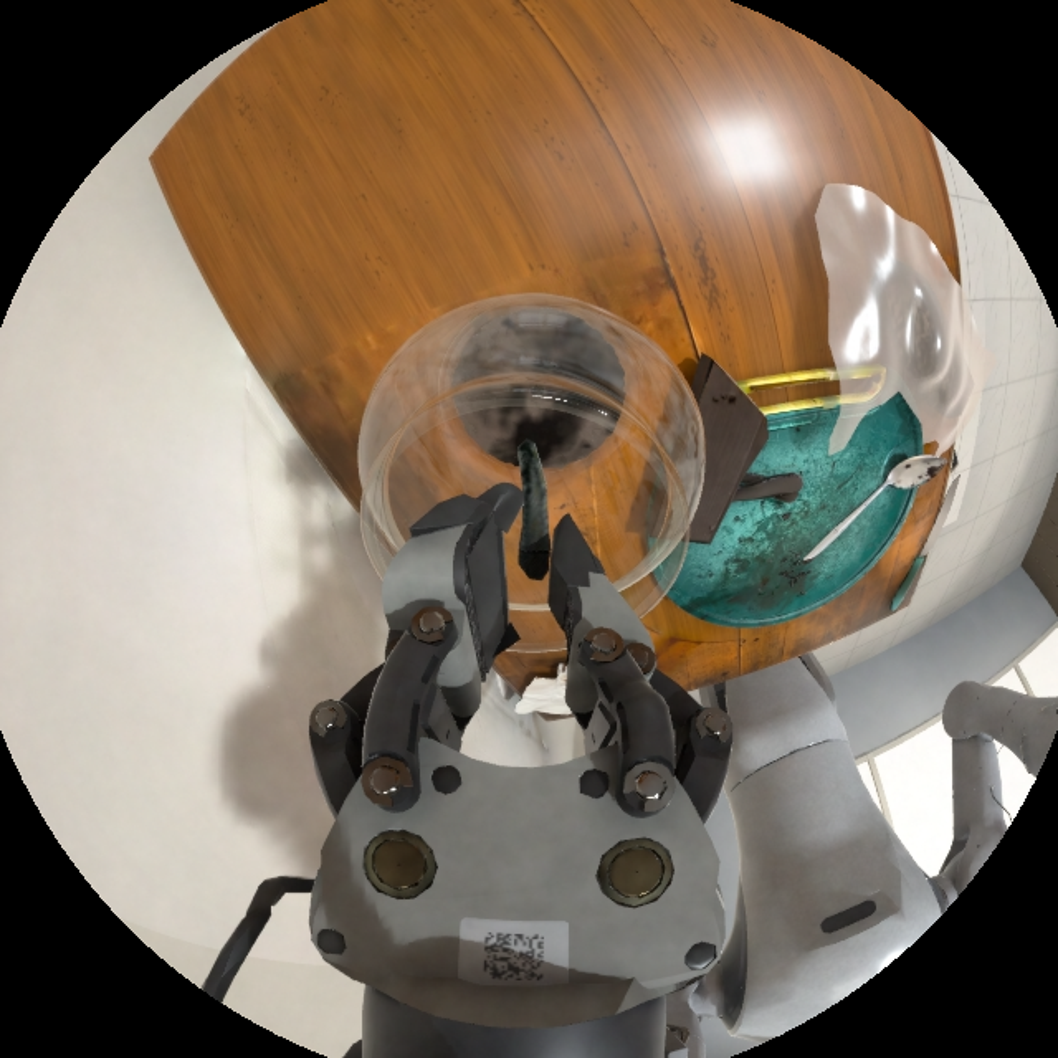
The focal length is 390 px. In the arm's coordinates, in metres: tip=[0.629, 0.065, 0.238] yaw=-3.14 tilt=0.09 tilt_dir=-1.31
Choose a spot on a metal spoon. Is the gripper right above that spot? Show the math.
Metal spoon: at (918, 463)
Where the gripper would land: (542, 396)
Error right in the picture ≈ 0.352 m
Error up in the picture ≈ -0.013 m
Picture right, in the arm's axes = (cos(yaw), sin(yaw)) = (cos(-3.14), sin(-3.14)) = (-1.000, -0.002)
Picture up, in the arm's axes = (-sin(yaw), cos(yaw)) = (0.002, -1.000)
Move = error right × picture right + error up × picture up = 0.352 × (-1.000, -0.002) + (-0.013) × (0.002, -1.000) = (-0.352, 0.012) m
Target = tip + move = (0.629, 0.065) + (-0.352, 0.012) = (0.277, 0.077) m
Length of the move = √((-0.352)² + 0.012²) = 0.352 m
Lined up (within 0.02 m)? 0.352 ≥ 0.02, so no
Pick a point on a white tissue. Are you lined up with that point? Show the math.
White tissue: at (551, 698)
Where the gripper would land: (542, 396)
Error right in the picture ≈ 0.017 m
Error up in the picture ≈ -0.391 m
Picture right, in the arm's axes = (cos(yaw), sin(yaw)) = (cos(-3.14), sin(-3.14)) = (-1.000, -0.002)
Picture up, in the arm's axes = (-sin(yaw), cos(yaw)) = (0.002, -1.000)
Move = error right × picture right + error up × picture up = 0.017 × (-1.000, -0.002) + (-0.391) × (0.002, -1.000) = (-0.018, 0.391) m
Target = tip + move = (0.629, 0.065) + (-0.018, 0.391) = (0.611, 0.456) m
Length of the move = √((-0.018)² + 0.391²) = 0.391 m
Lined up (within 0.02 m)? 0.391 ≥ 0.02, so no
